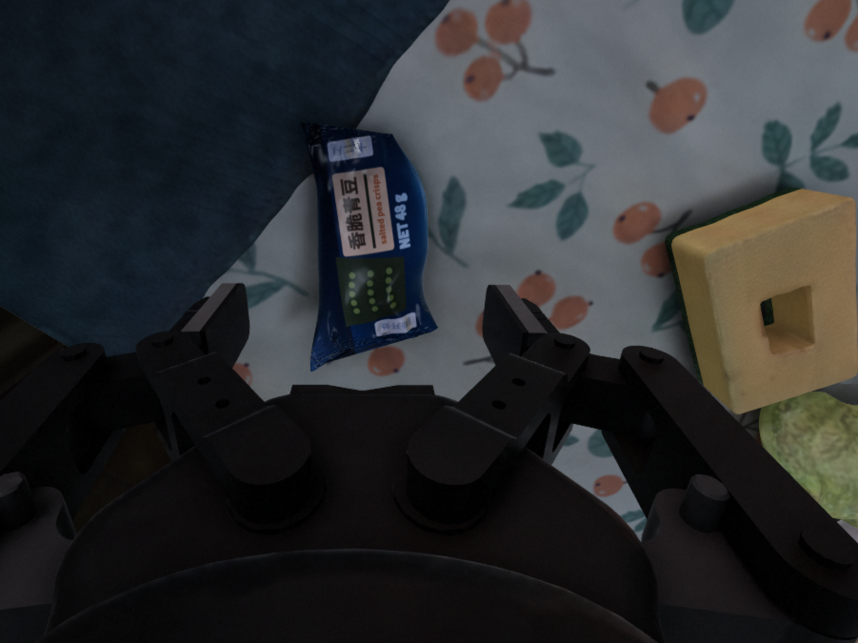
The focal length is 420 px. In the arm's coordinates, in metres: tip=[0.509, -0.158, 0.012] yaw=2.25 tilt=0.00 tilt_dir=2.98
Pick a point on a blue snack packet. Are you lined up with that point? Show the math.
Blue snack packet: at (379, 209)
Where the gripper would land: (367, 258)
Error right in the picture: about 0.006 m
Error up in the picture: about 0.022 m
Picture right, in the arm's axes = (cos(yaw), sin(yaw)) = (cos(2.25), sin(2.25)) = (-0.628, 0.778)
Picture up, in the arm's axes = (-sin(yaw), cos(yaw)) = (-0.778, -0.628)
Move = error right * picture right + error up * picture up = 0.006 * (-0.628, 0.778) + 0.022 * (-0.778, -0.628) = (-0.021, -0.009) m
Goal = tip + move = (0.509, -0.158) + (-0.021, -0.009) = (0.488, -0.167) m
Distance to move = sqrt((-0.021)^2 + (-0.009)^2) = 0.023 m
Lined up (within 0.02 m)? 0.023 >= 0.02, so no
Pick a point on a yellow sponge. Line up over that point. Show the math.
Yellow sponge: at (768, 245)
Where the gripper would land: (367, 258)
Error right in the picture: about 0.196 m
Error up in the picture: about 0.007 m
Picture right, in the arm's axes = (cos(yaw), sin(yaw)) = (cos(2.25), sin(2.25)) = (-0.628, 0.778)
Picture up, in the arm's axes = (-sin(yaw), cos(yaw)) = (-0.778, -0.628)
Move = error right * picture right + error up * picture up = 0.196 * (-0.628, 0.778) + 0.007 * (-0.778, -0.628) = (-0.129, 0.148) m
Goal = tip + move = (0.509, -0.158) + (-0.129, 0.148) = (0.380, -0.010) m
Distance to move = sqrt((-0.129)^2 + 0.148^2) = 0.196 m
Already lined up (within 0.02 m)? 0.196 >= 0.02, so no
